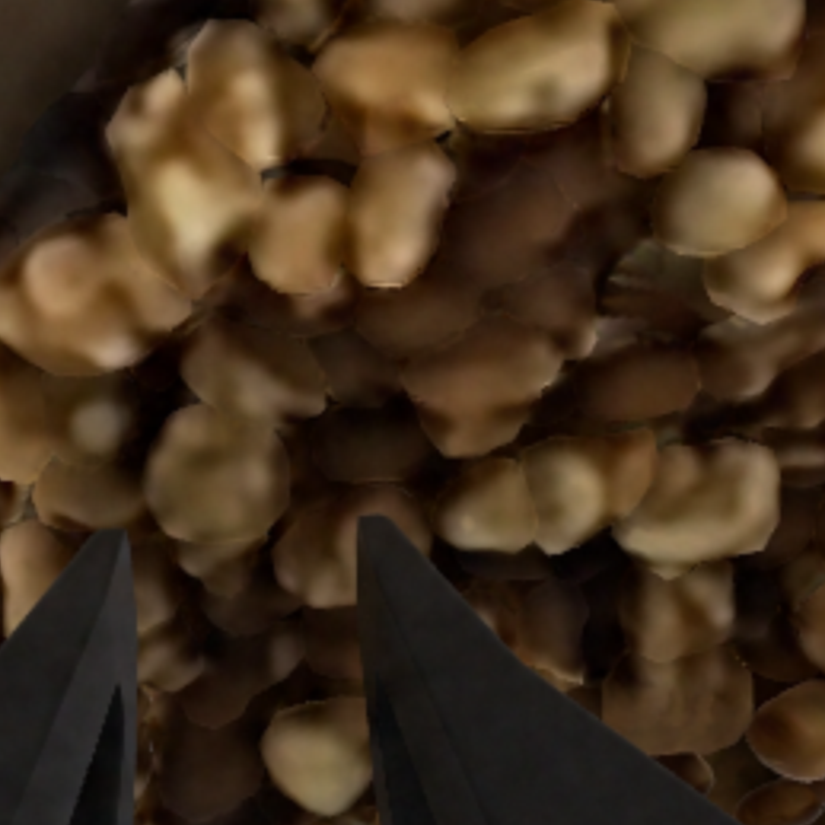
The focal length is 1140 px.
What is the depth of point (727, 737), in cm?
15.4
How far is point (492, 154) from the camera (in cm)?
11.5
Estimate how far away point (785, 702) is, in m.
0.156
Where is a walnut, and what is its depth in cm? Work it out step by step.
Location: (205, 479)
Opposite edges: (192, 541), (239, 424)
Size in the image = √((239 − 192)² + (541 − 424)²) = 126 px
Physical size ≈ 1.4 cm
Depth = focal length × physical size ÷ size in the image = 1140 × 1.4 ÷ 126 = 12.7 cm
